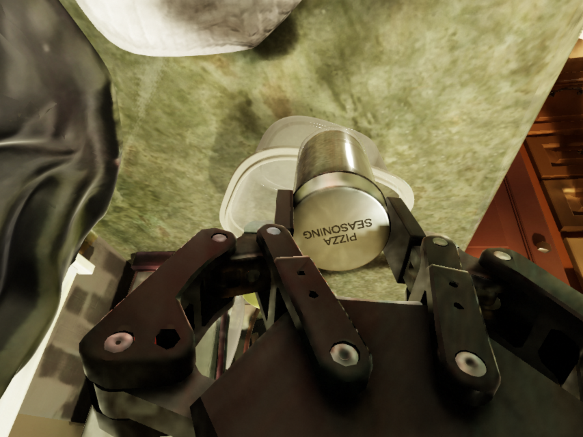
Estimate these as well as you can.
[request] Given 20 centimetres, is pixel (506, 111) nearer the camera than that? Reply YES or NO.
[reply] NO
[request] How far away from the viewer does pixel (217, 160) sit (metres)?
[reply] 0.450 metres
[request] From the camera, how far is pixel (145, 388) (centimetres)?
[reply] 7.5 centimetres
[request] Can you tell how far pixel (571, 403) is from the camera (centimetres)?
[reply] 7.7 centimetres
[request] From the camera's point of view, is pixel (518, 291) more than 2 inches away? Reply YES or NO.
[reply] YES
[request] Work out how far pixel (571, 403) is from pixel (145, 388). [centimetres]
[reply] 8.8 centimetres
